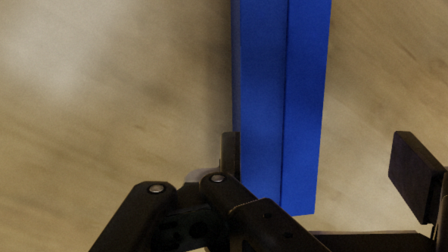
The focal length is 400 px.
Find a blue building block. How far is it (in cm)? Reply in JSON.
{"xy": [278, 68], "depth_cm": 18.0}
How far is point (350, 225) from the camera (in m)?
0.278
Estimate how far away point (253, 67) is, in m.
0.177
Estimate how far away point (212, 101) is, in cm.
20.6
